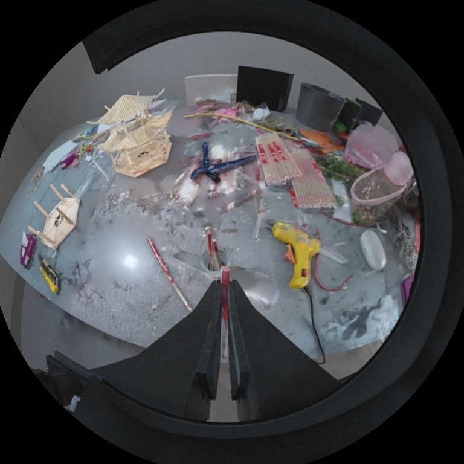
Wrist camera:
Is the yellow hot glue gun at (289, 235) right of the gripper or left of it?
right
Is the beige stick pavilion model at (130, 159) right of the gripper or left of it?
left
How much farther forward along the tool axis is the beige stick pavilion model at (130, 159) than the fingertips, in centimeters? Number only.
33.4
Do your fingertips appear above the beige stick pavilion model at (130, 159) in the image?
no
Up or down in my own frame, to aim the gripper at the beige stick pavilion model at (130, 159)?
up
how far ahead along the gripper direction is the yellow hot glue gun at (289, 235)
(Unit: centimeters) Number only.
20.0
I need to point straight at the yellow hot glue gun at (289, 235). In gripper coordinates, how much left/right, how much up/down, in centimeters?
11.7 right, then 7.3 down
